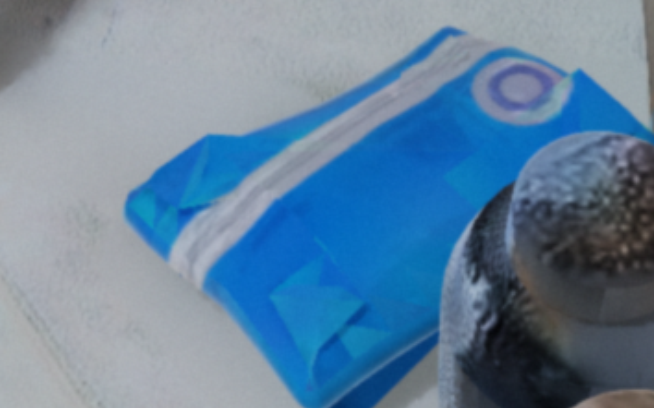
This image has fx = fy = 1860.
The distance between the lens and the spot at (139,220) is 73.2 cm.
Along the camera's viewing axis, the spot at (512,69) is 73.6 cm out.
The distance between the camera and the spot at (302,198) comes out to 70.5 cm.
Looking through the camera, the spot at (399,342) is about 68.4 cm away.
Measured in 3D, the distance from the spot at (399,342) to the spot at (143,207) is 12.1 cm.
